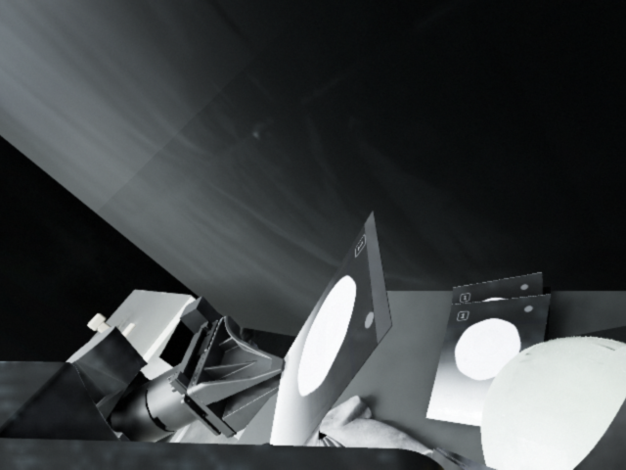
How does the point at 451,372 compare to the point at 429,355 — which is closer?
the point at 451,372

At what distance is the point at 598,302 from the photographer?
0.508 m

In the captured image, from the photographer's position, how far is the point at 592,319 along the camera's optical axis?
0.498 meters

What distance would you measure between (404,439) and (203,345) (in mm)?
287

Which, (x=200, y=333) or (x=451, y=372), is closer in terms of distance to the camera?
(x=200, y=333)

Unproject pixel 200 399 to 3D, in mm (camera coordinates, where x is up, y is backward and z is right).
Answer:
(-141, -373, -96)

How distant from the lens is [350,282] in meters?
0.287

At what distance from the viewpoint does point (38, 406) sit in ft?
0.147

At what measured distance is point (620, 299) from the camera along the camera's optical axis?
491 mm

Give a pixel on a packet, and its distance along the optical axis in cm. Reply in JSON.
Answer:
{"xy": [344, 336], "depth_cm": 24.9}

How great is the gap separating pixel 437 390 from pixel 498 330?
10.9cm

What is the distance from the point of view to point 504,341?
52.7 centimetres

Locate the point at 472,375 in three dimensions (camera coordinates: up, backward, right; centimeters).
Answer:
(-17.3, -53.0, 19.6)

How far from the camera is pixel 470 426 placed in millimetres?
511

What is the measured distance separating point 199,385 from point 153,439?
0.117m

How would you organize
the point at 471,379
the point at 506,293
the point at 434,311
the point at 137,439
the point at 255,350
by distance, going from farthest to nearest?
the point at 434,311 > the point at 506,293 > the point at 471,379 > the point at 137,439 > the point at 255,350

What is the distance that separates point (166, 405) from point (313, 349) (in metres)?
0.198

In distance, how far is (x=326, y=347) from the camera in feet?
0.889
